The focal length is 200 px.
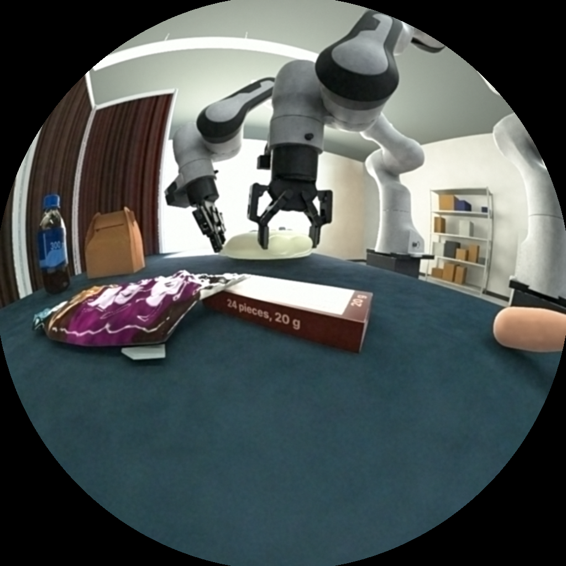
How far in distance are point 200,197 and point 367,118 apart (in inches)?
13.88

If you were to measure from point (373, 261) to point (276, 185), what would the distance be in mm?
475

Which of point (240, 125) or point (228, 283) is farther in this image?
point (240, 125)

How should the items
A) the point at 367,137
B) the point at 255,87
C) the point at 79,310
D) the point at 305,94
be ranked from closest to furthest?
the point at 79,310, the point at 305,94, the point at 255,87, the point at 367,137

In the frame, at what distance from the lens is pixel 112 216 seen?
29.7cm

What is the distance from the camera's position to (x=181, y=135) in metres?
0.332

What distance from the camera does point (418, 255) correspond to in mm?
524

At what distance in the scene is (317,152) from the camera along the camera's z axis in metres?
0.253

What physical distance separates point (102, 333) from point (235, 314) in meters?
0.090

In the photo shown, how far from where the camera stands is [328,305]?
0.110 meters

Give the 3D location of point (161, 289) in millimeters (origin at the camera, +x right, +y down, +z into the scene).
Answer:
(-68, 4, 97)

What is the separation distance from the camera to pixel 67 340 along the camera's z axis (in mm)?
63

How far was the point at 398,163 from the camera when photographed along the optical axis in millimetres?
466

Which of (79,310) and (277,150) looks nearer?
(79,310)

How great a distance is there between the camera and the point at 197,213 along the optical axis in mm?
359

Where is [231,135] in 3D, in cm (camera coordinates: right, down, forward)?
(-10.4, -29.8, 31.4)

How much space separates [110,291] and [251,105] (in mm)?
430

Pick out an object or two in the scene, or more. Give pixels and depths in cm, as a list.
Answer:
- brown cardboard carry box (113, 248): 28.6 cm
- toy hammer (502, 332): 6.4 cm
- drink bottle (62, 278): 17.4 cm
